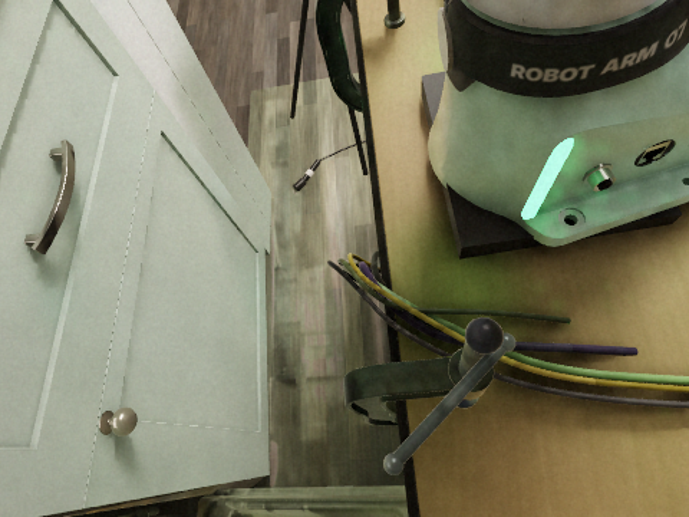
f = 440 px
Operator: Estimate how far from the lens the spot at (553, 105) is.
Robot: 23.7 centimetres
Operator: How far is the spot at (66, 227) from me, looking through this camera?
Robot: 47.1 centimetres
Operator: Who's closer to the camera, the spot at (302, 128) or the cabinet door at (172, 319)?
Robot: The cabinet door at (172, 319)
Operator: How far into the scene is the spot at (305, 194), counting from the camera?
Robot: 130.4 centimetres
Operator: Is the spot at (224, 477) or the spot at (541, 158) the nearer one?
Robot: The spot at (541, 158)
Operator: please estimate depth for the spot at (543, 221)
Robot: 30.5 centimetres
